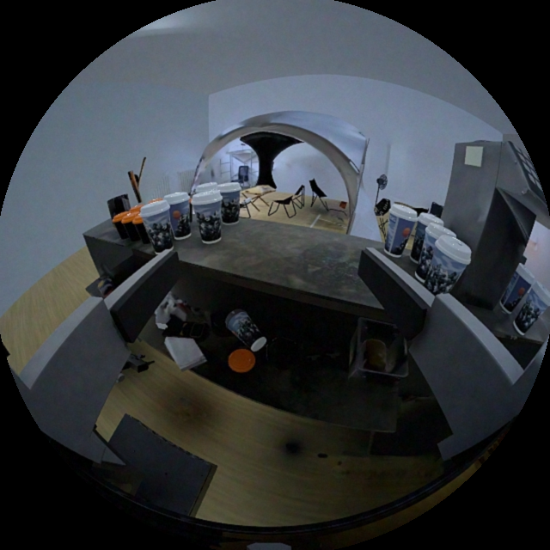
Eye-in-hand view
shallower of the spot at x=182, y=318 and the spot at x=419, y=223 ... the spot at x=419, y=223
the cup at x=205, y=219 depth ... 498 mm
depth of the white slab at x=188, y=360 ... 554 mm
